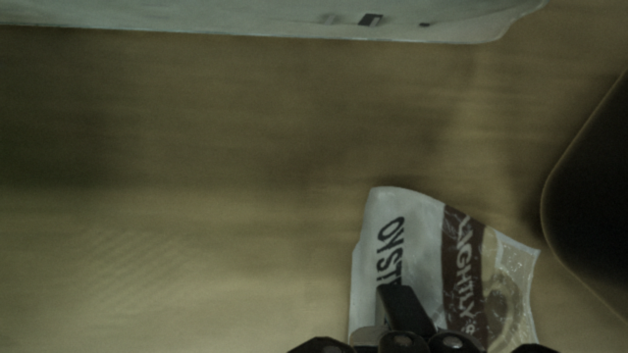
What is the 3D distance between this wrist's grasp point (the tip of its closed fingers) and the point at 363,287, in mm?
12

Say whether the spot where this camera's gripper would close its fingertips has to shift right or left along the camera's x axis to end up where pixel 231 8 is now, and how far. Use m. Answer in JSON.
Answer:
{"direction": "left", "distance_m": 0.049}

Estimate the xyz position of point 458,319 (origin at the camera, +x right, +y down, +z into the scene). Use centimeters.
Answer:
(4.7, 4.7, 15.9)

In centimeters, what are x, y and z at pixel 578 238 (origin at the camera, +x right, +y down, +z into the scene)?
(8.2, 1.9, 15.1)

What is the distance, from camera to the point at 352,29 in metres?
0.154

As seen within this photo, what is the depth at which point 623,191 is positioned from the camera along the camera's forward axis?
0.134 m

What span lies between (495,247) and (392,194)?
0.037 m

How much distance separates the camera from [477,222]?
0.162 meters

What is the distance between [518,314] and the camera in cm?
15.7

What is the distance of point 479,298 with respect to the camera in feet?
0.515

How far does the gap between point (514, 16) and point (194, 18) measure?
0.092m

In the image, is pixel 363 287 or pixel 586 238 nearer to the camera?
pixel 586 238

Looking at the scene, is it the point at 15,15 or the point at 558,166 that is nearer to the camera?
the point at 15,15

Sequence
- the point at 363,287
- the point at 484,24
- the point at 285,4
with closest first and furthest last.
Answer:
the point at 285,4
the point at 484,24
the point at 363,287

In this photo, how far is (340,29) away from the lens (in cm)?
15.4

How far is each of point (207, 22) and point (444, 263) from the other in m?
0.106

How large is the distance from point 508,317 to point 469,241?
2.7cm

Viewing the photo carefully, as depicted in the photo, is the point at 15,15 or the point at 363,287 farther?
the point at 363,287

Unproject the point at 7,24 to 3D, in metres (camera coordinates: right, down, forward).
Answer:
(-0.091, -0.045, 0.145)

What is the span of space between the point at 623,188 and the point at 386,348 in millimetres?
80

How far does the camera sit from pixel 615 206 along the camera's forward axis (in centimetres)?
13.5

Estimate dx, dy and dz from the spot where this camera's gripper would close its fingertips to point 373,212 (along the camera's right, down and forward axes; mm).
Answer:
(-6, -33, 5)

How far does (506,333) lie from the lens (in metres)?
0.160

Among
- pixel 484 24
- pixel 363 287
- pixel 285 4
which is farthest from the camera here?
pixel 363 287

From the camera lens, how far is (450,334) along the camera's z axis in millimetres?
123

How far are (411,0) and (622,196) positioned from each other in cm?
7.8
